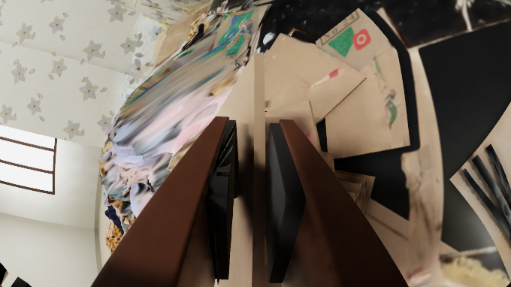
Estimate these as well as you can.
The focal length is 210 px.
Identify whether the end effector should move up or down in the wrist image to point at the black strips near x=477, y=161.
down
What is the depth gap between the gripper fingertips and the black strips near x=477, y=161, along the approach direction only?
0.028 m
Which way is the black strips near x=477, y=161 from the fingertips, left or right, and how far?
right: 0.180 m
